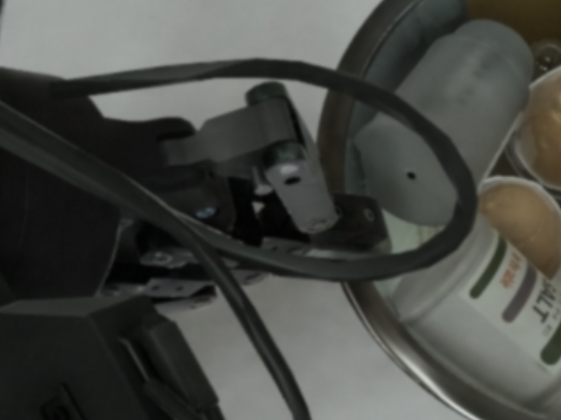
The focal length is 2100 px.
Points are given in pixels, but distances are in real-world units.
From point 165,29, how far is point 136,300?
376 millimetres

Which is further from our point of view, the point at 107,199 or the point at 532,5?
the point at 532,5

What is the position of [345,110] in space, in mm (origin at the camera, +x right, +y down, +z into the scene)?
(21, -32, 683)

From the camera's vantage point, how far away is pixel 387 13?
0.698 meters

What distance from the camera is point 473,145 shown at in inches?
26.52

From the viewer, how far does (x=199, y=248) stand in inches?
17.34

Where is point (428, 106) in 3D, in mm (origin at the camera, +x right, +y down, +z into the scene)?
(47, -33, 675)

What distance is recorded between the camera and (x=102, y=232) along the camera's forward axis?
557 mm

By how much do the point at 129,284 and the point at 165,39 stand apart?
0.857 feet

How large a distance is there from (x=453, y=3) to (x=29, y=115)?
211 millimetres

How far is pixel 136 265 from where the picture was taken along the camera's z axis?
612 mm

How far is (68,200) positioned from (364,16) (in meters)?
0.327

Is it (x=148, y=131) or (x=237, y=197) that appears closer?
(x=148, y=131)

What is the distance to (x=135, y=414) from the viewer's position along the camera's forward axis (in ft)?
1.563

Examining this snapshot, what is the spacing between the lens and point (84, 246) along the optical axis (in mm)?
554

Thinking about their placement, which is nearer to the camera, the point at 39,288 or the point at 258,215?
the point at 39,288

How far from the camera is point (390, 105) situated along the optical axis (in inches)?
19.39
